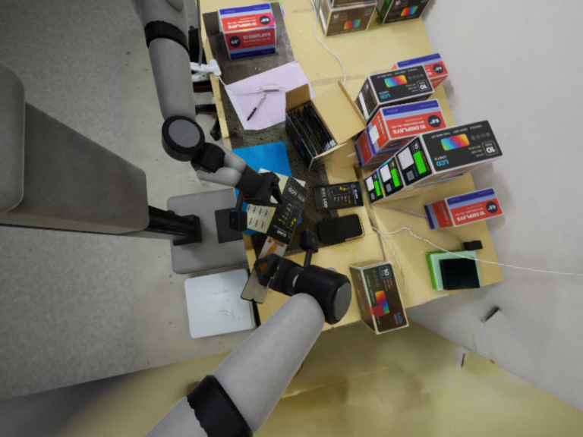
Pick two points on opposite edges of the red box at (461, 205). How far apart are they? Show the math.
True size ~ 9.1 cm
Opposite edges: (459, 195), (466, 223)
Size in pixels = sqrt((466 - 459)**2 + (223 - 195)**2) = 29 px
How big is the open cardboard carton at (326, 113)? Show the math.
True size ~ 22.9 cm
Opposite edges: (288, 137), (352, 99)
Size in pixels = sqrt((352 - 288)**2 + (137 - 99)**2) = 74 px
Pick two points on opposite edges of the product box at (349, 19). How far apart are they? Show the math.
True size ~ 20.2 cm
Opposite edges: (318, 18), (370, 20)
Size in pixels = sqrt((370 - 318)**2 + (20 - 18)**2) = 52 px
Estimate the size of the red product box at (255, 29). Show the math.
True size ~ 17.9 cm
Opposite edges: (223, 34), (276, 27)
Size in pixels = sqrt((276 - 223)**2 + (34 - 27)**2) = 53 px
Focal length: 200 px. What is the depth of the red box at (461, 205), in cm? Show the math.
Depth = focal length * true size / size in pixels = 200 * 9.1 / 29 = 62.8 cm
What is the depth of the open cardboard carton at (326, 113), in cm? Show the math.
Depth = focal length * true size / size in pixels = 200 * 22.9 / 74 = 61.9 cm
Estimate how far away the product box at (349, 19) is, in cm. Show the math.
Depth = focal length * true size / size in pixels = 200 * 20.2 / 52 = 77.7 cm
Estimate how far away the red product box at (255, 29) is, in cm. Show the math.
Depth = focal length * true size / size in pixels = 200 * 17.9 / 53 = 67.5 cm
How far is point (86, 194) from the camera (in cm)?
34.8
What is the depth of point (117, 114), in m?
1.458
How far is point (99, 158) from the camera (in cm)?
38.7
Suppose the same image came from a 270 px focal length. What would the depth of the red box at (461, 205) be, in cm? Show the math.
Depth = focal length * true size / size in pixels = 270 * 9.1 / 29 = 84.7 cm
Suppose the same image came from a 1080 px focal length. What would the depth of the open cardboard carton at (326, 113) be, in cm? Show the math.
Depth = focal length * true size / size in pixels = 1080 * 22.9 / 74 = 334.2 cm
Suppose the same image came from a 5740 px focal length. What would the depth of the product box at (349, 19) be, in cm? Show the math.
Depth = focal length * true size / size in pixels = 5740 * 20.2 / 52 = 2229.8 cm
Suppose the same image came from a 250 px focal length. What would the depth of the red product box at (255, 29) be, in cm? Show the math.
Depth = focal length * true size / size in pixels = 250 * 17.9 / 53 = 84.4 cm
